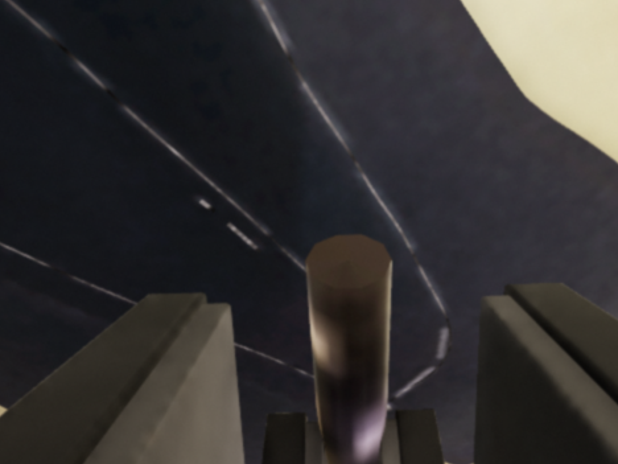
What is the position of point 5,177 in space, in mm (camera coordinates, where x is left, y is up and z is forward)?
(103, 18, 196)

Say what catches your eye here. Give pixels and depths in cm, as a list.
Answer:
- slim tapered rod (345, 387): 7.4 cm

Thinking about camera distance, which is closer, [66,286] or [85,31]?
[85,31]

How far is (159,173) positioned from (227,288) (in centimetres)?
5.7

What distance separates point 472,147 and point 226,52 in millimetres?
84

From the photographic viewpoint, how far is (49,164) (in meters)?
0.193

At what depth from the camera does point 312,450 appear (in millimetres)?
87

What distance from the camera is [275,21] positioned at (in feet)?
0.530

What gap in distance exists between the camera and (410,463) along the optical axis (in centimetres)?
8.3

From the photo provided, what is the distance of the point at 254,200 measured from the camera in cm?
19.9

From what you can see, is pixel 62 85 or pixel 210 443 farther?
pixel 62 85

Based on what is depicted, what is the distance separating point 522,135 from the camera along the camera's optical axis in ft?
0.592

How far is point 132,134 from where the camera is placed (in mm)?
185

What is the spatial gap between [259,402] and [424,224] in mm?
135

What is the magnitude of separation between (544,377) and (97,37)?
0.163 meters

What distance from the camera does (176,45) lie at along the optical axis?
0.547ft

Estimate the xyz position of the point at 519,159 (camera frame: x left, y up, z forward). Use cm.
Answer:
(-7.3, 2.5, 18.6)

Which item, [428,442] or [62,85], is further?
[62,85]
